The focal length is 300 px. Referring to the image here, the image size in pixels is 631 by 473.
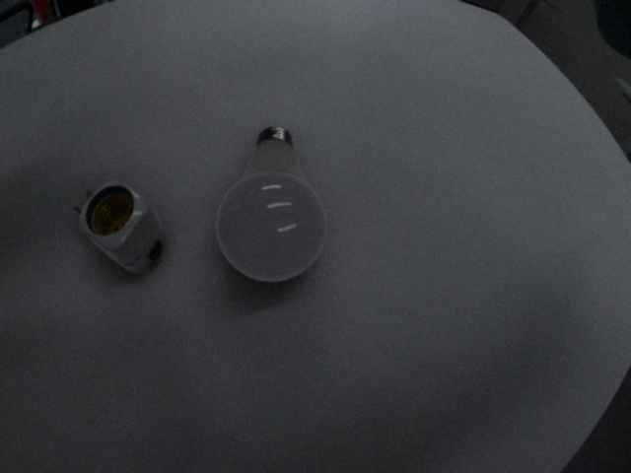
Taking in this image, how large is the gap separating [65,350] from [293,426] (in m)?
0.153

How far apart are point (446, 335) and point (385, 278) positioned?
60 millimetres

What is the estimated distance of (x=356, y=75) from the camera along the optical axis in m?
0.291

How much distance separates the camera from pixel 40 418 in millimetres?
114

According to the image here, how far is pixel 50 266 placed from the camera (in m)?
0.157

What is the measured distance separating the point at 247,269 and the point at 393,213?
0.406 ft

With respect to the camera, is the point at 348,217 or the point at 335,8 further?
the point at 335,8

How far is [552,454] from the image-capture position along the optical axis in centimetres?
15.5

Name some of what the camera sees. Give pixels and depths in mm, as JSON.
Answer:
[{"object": "white light bulb", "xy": [288, 216], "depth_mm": 139}, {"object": "white bulb socket", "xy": [105, 220], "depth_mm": 157}]

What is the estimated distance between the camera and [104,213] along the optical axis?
153 mm

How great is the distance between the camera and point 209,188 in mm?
204

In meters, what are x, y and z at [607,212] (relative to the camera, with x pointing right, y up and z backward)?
(0.441, 0.036, -0.305)

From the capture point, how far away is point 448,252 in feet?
0.712

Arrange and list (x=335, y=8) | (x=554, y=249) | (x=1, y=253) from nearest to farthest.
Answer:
(x=1, y=253) → (x=554, y=249) → (x=335, y=8)

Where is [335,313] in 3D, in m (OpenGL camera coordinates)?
(0.013, -0.048, -0.184)

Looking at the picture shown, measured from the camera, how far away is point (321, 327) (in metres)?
0.178

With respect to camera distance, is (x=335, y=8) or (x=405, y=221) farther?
(x=335, y=8)

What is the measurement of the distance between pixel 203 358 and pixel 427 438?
5.91 inches
